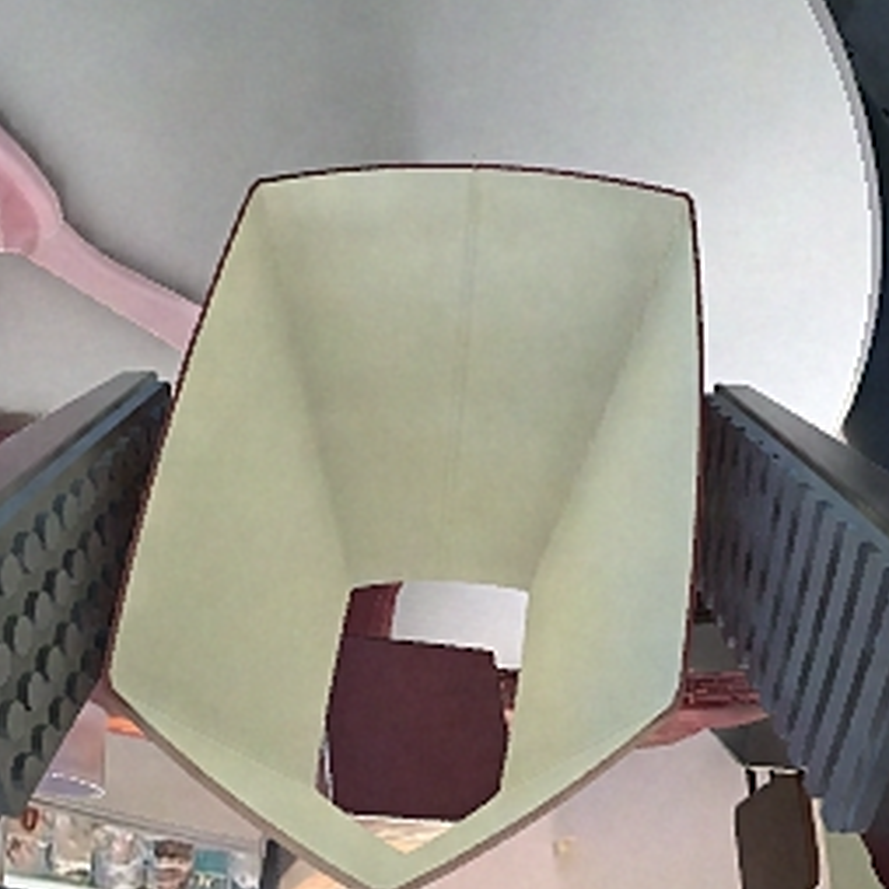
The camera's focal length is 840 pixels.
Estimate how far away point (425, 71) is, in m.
0.18
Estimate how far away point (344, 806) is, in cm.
24.0
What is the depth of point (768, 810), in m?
1.34
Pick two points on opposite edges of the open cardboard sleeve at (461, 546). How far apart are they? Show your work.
Real span ~ 5.2 cm
Opposite edges: (140, 511), (695, 573)
Span in pixels = sqrt((695 - 140)**2 + (573 - 511)**2) = 558 px
